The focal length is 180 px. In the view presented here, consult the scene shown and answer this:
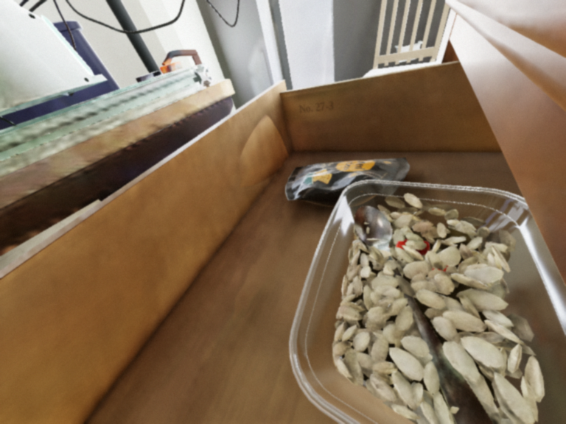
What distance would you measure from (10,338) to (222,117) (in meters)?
0.451

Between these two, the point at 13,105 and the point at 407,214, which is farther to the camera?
the point at 13,105

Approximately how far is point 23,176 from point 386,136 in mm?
550

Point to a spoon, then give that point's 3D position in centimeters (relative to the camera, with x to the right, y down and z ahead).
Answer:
(454,390), at (10.0, 10.4, 10.8)

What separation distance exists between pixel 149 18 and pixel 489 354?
4.629 ft

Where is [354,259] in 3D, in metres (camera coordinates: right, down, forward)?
(0.066, 0.044, 0.172)

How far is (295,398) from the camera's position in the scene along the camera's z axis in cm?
14.4

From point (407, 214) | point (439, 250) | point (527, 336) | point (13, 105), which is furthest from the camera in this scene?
point (13, 105)

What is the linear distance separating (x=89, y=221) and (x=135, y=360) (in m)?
0.153

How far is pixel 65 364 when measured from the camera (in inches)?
5.88

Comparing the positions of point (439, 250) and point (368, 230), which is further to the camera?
point (368, 230)

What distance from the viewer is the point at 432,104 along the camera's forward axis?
26.6 cm

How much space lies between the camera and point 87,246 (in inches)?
5.90

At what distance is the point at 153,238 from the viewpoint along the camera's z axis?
0.635ft

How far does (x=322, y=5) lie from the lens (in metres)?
1.299

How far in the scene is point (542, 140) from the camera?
0.196 ft

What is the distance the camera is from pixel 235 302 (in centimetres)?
21.0

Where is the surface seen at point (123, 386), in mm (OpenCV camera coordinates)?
(-154, 169, 178)
